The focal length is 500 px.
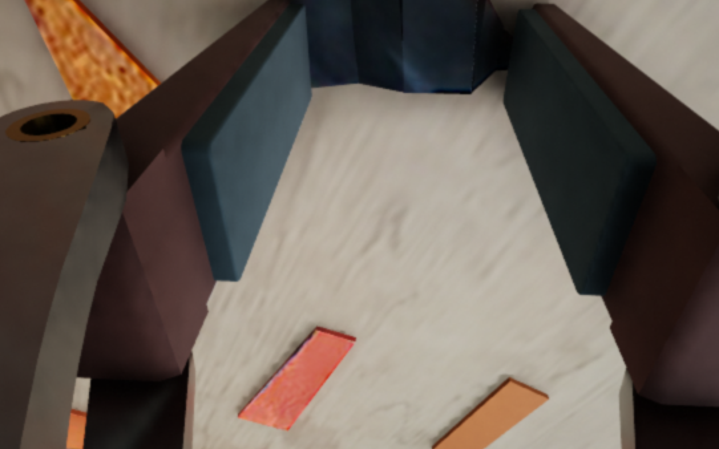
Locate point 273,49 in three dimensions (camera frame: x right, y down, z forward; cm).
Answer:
(-1.3, -2.6, 7.4)

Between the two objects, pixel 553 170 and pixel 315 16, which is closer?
pixel 553 170

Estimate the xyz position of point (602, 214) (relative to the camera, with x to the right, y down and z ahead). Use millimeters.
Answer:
(26, -1, 53)

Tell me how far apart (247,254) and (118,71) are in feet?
0.222

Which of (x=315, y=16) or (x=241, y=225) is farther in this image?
(x=315, y=16)

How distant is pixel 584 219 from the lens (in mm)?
58

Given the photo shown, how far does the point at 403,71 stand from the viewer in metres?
0.094

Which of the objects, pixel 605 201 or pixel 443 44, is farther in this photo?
pixel 443 44

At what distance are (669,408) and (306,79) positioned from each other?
82 mm

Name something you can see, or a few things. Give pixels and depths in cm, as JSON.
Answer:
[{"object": "red strip", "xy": [267, 401], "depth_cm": 17.9}]

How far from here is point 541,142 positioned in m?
0.076

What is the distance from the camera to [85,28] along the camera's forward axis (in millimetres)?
103

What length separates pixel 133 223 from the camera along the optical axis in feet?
0.139

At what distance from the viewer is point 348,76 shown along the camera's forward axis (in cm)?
10.5

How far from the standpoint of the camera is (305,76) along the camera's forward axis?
0.100 metres

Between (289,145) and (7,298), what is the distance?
0.212ft

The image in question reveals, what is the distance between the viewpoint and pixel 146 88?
0.361 ft

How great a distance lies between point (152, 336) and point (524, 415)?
158mm
